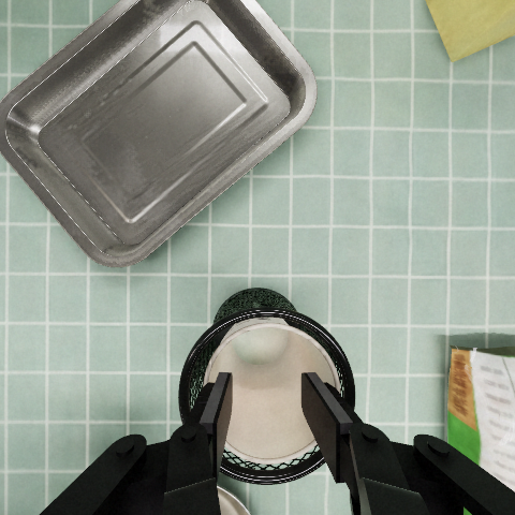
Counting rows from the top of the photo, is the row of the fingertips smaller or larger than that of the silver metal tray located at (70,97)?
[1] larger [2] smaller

[1]

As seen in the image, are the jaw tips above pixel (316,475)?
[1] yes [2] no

[1]

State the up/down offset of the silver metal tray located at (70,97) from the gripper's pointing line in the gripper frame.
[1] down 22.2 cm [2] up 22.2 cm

[2]

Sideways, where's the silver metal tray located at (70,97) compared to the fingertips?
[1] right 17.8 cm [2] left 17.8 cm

[2]

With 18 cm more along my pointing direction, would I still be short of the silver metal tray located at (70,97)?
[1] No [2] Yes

[1]

